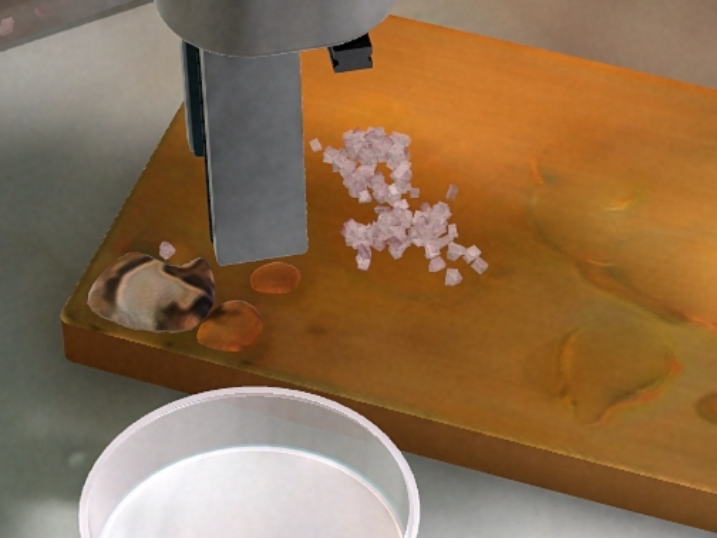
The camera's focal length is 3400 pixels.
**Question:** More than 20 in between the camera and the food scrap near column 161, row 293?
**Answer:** yes

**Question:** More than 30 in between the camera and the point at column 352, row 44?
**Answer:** no

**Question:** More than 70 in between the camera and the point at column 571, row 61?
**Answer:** no

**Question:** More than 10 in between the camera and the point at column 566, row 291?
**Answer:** yes

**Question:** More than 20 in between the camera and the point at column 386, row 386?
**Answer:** yes

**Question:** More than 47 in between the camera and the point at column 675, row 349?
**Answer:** no

